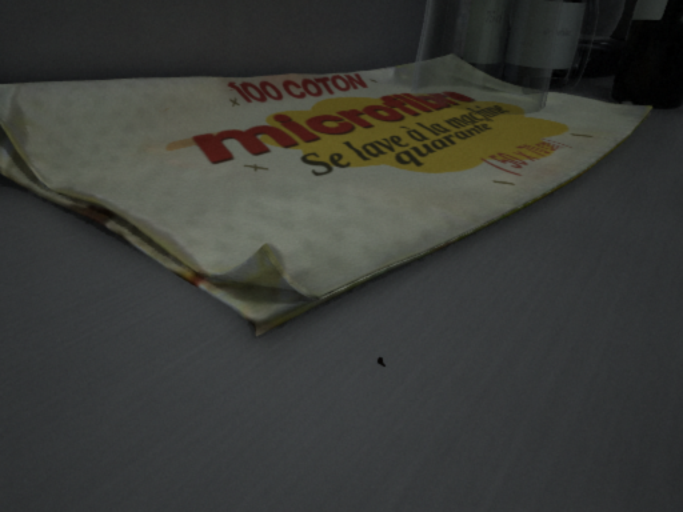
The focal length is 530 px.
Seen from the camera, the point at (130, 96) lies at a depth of 33.9 cm.
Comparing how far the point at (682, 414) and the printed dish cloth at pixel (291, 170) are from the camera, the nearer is the point at (682, 414).
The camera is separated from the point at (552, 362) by 17.1 cm.
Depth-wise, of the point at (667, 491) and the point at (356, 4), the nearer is the point at (667, 491).
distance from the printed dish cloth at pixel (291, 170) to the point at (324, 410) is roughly 18.3 cm
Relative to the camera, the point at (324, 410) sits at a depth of 14.7 cm.
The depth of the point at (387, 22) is 59.7 cm.
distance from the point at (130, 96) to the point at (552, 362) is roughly 29.8 cm
